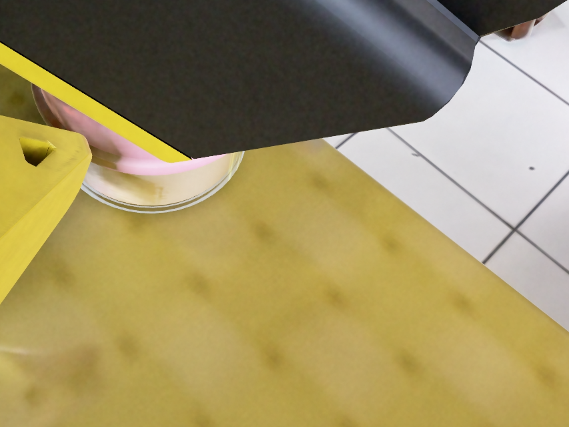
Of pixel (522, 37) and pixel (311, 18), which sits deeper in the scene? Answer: pixel (522, 37)
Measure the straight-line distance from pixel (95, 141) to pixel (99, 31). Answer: ~84 millimeters
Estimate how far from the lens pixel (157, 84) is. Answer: ~72 millimeters
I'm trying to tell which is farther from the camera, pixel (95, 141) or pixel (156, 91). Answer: pixel (95, 141)
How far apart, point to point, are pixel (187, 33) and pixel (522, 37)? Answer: ~1364 millimeters
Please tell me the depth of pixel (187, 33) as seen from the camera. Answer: ~64 millimeters
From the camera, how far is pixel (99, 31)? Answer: ~67 millimeters
